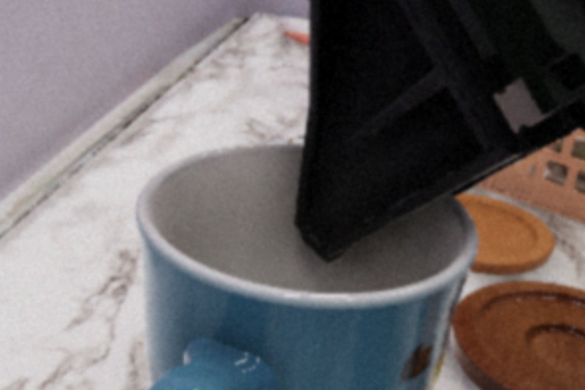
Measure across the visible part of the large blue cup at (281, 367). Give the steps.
Actual size ≈ 7.0 cm
Edge pixels: (146, 355), (436, 382)
Size in pixels = √((436 − 146)² + (382 − 355)²) = 291 px
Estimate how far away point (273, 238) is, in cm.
25.4
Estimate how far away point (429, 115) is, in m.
0.209
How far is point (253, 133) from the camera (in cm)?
65.8
